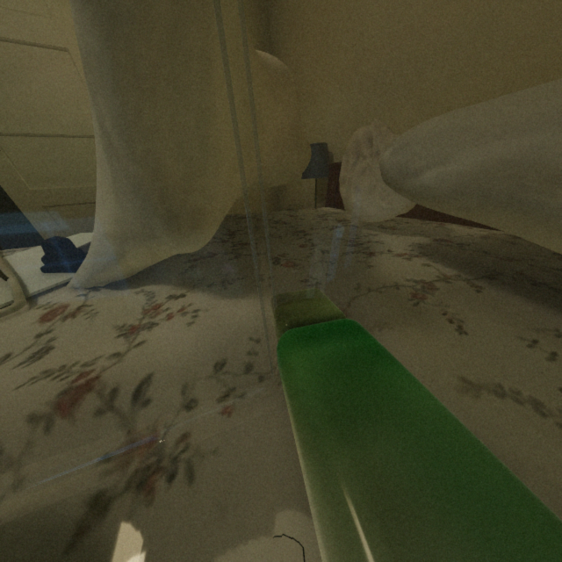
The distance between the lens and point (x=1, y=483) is 9.2 cm.
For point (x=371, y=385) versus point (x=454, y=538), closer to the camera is point (x=454, y=538).
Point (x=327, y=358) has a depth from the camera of 7.3 cm.
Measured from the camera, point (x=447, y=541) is 3.3 cm away.
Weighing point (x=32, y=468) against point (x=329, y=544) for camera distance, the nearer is point (x=329, y=544).
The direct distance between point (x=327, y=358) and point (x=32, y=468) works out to 18.0 cm.
